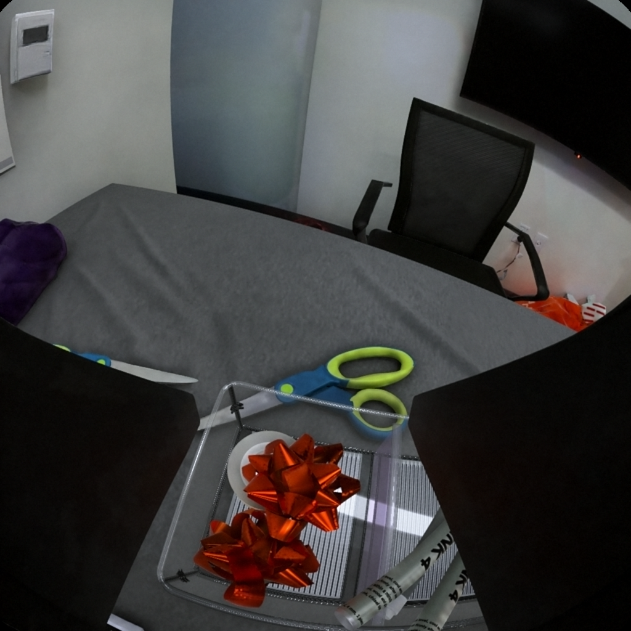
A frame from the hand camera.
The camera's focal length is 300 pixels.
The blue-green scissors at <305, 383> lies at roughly 23 centimeters from the camera.
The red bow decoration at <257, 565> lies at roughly 12 centimeters from the camera.
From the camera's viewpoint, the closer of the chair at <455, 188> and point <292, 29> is the chair at <455, 188>.
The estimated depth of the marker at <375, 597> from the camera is 9 centimeters.
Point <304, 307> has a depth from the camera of 31 centimeters.
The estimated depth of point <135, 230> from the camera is 37 centimeters.
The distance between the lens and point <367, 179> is 147 centimeters.
